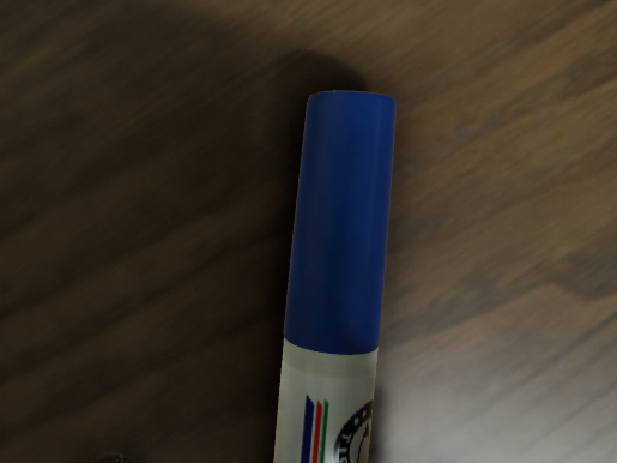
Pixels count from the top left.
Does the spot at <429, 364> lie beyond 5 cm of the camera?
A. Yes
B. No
A. Yes
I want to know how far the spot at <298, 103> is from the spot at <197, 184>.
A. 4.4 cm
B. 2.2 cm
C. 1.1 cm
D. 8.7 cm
B. 2.2 cm
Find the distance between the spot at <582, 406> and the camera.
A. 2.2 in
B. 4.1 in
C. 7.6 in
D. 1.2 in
B. 4.1 in
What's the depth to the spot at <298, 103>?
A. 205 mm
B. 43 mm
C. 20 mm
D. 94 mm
D. 94 mm
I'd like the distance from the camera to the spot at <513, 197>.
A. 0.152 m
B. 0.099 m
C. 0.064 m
B. 0.099 m
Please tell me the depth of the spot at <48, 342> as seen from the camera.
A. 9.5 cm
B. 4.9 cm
A. 9.5 cm
